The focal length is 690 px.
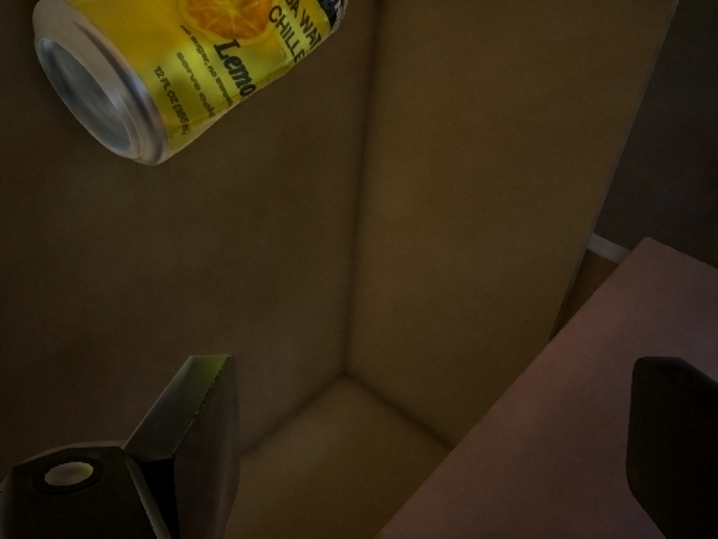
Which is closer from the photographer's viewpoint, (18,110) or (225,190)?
(18,110)

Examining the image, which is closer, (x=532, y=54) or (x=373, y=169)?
(x=532, y=54)

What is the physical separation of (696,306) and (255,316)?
263 millimetres

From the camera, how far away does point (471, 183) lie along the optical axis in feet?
1.36

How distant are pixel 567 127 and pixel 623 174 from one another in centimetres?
87.0

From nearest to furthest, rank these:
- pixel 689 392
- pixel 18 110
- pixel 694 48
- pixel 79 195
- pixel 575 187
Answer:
pixel 689 392
pixel 18 110
pixel 79 195
pixel 575 187
pixel 694 48

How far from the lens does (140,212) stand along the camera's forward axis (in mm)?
332

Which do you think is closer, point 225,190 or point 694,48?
point 225,190

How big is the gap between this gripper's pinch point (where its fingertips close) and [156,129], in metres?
0.16

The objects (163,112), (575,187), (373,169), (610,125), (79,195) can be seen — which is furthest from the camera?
(373,169)

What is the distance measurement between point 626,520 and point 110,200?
253 mm

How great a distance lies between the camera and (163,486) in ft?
0.23

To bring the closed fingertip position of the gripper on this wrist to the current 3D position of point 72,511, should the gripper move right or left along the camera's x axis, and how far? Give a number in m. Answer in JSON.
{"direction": "left", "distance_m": 0.035}

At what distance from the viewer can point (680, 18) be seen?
987mm

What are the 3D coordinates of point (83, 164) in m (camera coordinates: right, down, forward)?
(-0.118, -0.045, 0.294)

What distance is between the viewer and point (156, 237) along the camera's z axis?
34.9 centimetres

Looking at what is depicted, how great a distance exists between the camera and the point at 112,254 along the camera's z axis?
1.086ft

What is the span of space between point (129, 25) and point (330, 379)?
0.41m

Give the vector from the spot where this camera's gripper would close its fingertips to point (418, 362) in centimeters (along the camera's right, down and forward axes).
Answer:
(3.5, 5.0, 42.0)

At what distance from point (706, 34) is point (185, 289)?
903 mm

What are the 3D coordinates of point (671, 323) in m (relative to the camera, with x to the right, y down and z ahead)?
(0.153, 0.026, 0.337)

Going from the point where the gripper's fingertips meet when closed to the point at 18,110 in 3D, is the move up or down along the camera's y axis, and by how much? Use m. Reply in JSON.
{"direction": "up", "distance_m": 0.082}

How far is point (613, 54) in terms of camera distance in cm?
32.5

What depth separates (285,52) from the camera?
251 millimetres

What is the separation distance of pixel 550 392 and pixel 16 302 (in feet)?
0.78

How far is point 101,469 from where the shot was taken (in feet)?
0.20

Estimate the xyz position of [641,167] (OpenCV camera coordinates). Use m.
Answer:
(0.465, -0.167, 1.129)
